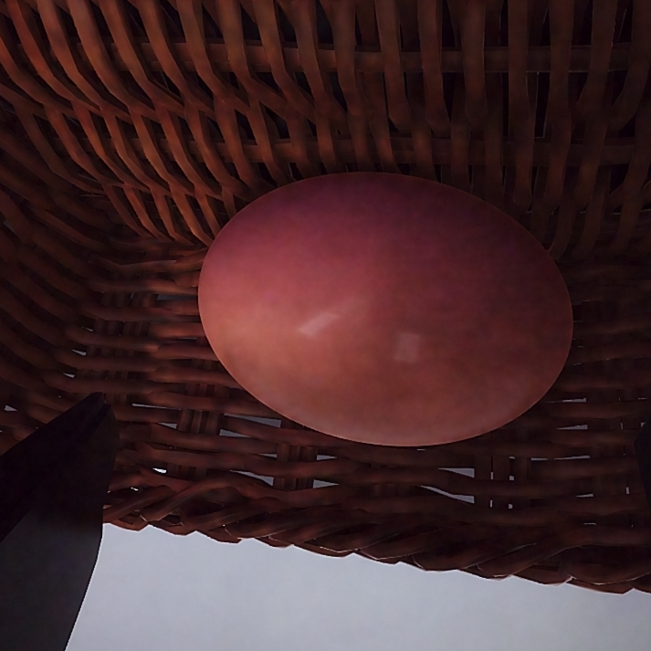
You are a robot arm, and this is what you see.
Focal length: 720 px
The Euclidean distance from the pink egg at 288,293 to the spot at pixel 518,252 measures 3.3 cm.
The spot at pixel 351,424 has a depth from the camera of 10.6 cm.
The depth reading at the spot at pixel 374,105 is 11.1 cm.
